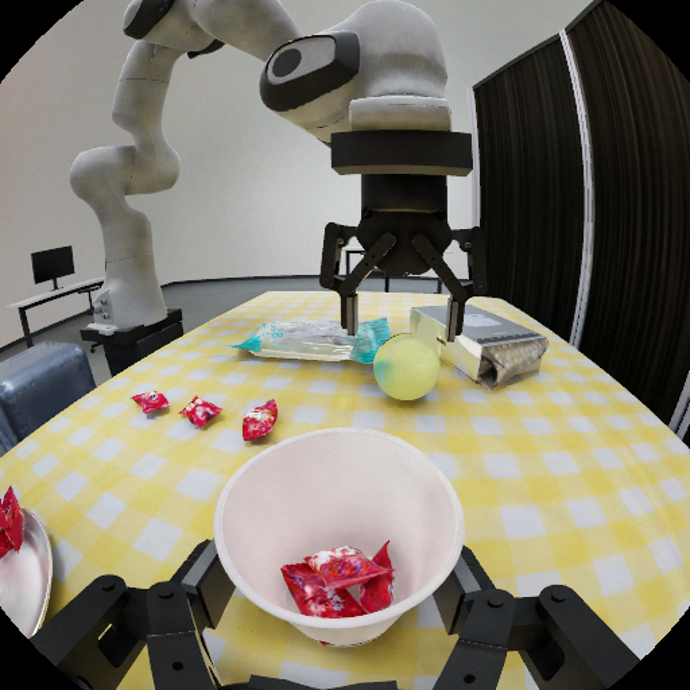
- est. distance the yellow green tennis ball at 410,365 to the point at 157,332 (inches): 20.8
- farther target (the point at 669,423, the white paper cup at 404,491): point at 669,423
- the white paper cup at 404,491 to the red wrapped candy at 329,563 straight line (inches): 1.8
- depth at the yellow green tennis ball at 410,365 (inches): 10.1
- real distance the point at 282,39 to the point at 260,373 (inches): 18.0
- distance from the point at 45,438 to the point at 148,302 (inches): 14.8
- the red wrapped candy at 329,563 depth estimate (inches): 4.1
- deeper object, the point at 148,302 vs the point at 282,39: point at 148,302
